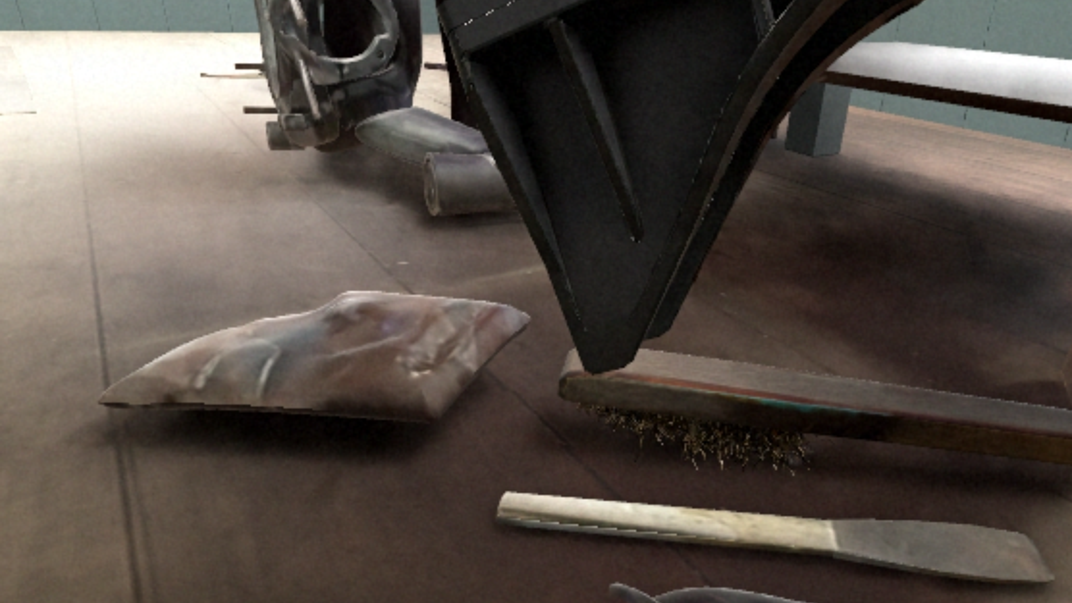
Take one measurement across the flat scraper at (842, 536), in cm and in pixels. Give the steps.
Actual size ≈ 24.2 cm
Edges: (501, 498), (1044, 560)
Apparent size = √((1044 − 501)² + (560 − 498)²) = 547 px
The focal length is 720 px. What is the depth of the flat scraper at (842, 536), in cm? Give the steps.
Depth = focal length × actual size ÷ apparent size = 720 × 24.2 ÷ 547 = 31.9 cm
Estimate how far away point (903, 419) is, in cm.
35.9
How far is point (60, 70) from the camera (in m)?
1.493
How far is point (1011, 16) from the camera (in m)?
1.287
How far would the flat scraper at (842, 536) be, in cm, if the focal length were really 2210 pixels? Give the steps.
Depth = focal length × actual size ÷ apparent size = 2210 × 24.2 ÷ 547 = 97.8 cm
